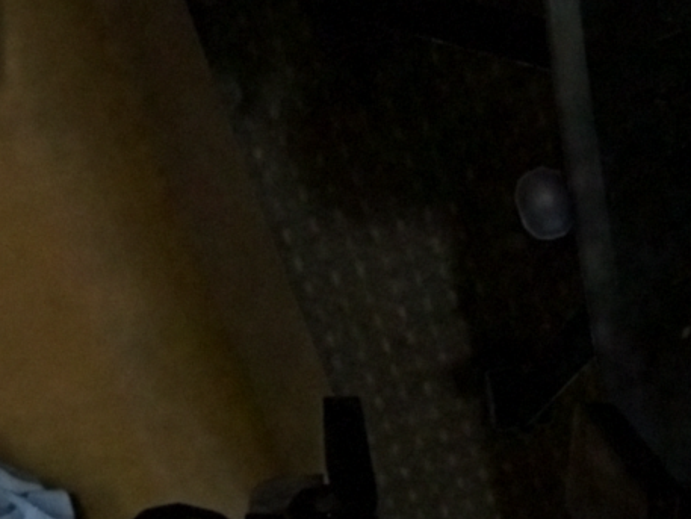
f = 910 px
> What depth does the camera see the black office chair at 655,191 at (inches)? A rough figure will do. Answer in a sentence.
In camera coordinates, the black office chair at 655,191 has a depth of 15 inches.
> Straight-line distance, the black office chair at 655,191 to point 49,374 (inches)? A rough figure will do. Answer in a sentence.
The direct distance between the black office chair at 655,191 and point 49,374 works out to 11 inches.
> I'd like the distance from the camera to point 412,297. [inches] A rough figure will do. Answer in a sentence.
From the viewpoint of this photo, point 412,297 is 35 inches away.
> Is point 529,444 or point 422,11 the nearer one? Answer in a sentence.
Between point 529,444 and point 422,11, the lens is nearest to point 422,11.
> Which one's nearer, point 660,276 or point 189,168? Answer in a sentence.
Comparing point 660,276 with point 189,168, the nearer to the camera is point 660,276.
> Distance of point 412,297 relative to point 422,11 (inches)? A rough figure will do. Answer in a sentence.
Measured point to point, point 422,11 and point 412,297 are 11 inches apart.
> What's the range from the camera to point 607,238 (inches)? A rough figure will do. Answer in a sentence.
From the lens, point 607,238 is about 15 inches away.
